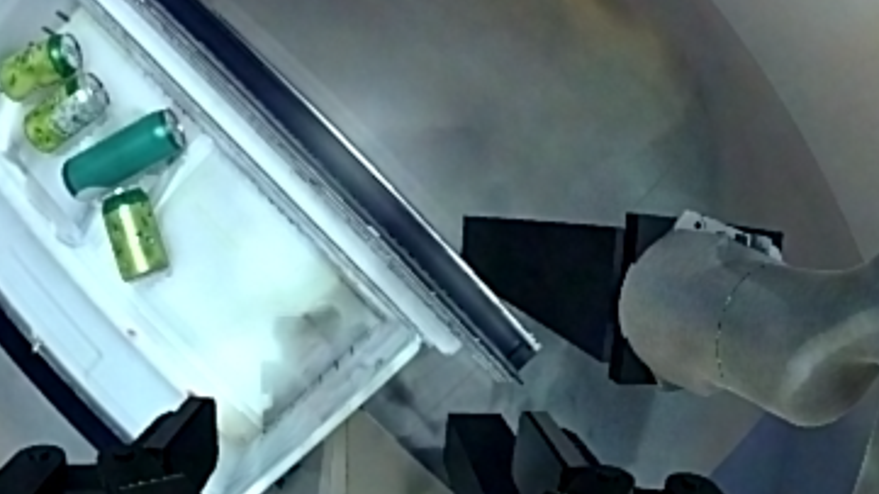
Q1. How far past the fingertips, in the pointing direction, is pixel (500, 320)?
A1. about 36.1 centimetres

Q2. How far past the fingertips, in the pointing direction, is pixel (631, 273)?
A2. about 32.9 centimetres

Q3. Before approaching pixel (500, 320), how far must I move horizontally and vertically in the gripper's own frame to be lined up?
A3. 12.4 centimetres to the right and 4.7 centimetres down

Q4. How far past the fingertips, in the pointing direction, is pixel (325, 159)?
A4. about 35.7 centimetres

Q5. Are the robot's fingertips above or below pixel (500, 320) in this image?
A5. below

